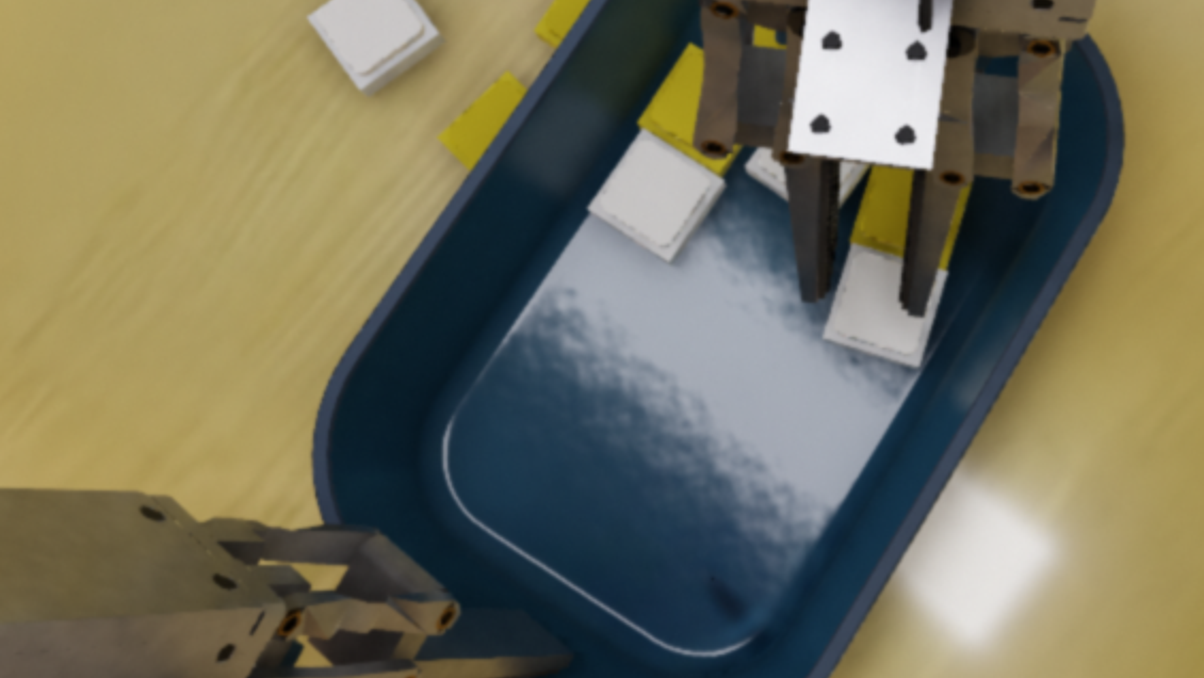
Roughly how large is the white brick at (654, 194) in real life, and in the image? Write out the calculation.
Actual size ≈ 3.1 cm
Edge pixels: (615, 168), (698, 224)
Apparent size = √((698 − 615)² + (224 − 168)²) = 100 px
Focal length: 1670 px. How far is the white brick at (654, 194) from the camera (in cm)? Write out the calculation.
Distance from the camera = focal length × actual size ÷ apparent size = 1670 × 3.1 ÷ 100 = 51.8 cm
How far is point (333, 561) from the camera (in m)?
0.39
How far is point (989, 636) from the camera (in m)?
0.51
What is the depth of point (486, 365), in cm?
52.5
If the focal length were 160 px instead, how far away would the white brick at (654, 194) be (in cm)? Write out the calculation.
Distance from the camera = focal length × actual size ÷ apparent size = 160 × 3.1 ÷ 100 = 5.0 cm
